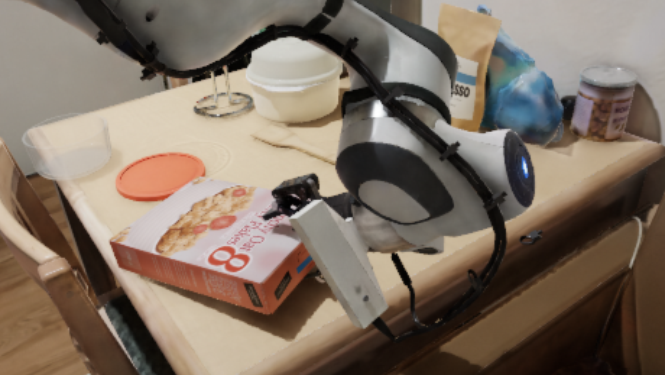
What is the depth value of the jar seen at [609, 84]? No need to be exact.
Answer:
Roughly 100 centimeters
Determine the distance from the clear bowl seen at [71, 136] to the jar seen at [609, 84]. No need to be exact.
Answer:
Roughly 100 centimeters
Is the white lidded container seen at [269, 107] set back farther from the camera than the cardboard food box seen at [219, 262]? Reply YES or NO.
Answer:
YES
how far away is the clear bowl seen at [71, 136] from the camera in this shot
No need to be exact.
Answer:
Roughly 110 centimeters
